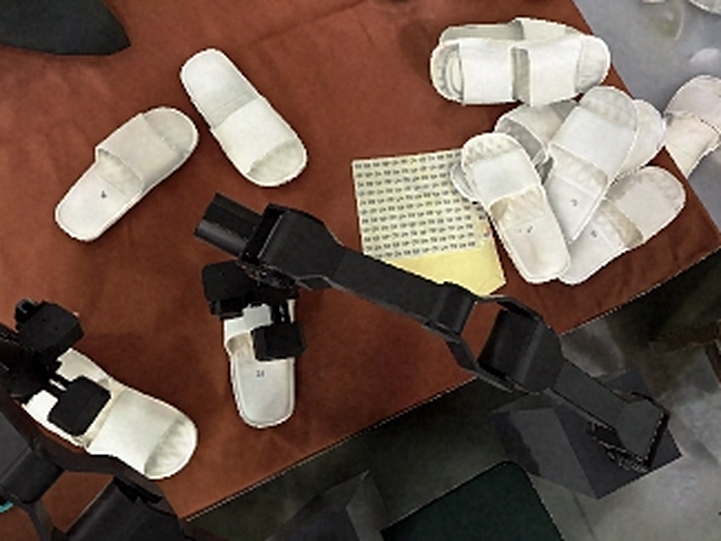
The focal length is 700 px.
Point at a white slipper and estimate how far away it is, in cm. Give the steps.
Location: (105, 185)
Edge pixels: (60, 224), (185, 115)
Apparent size = sqrt((185 - 60)**2 + (224 - 115)**2) = 166 px
Physical size ~ 23.6 cm
Distance from the camera = focal length * physical size / apparent size = 700 * 23.6 / 166 = 99.5 cm
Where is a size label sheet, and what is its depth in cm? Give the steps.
Location: (391, 227)
Edge pixels: (359, 212), (467, 198)
Apparent size = sqrt((467 - 359)**2 + (212 - 198)**2) = 109 px
Physical size ~ 16.4 cm
Distance from the camera = focal length * physical size / apparent size = 700 * 16.4 / 109 = 105.3 cm
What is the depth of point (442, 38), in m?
1.09
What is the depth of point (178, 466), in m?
0.91
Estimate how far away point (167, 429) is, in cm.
90.2
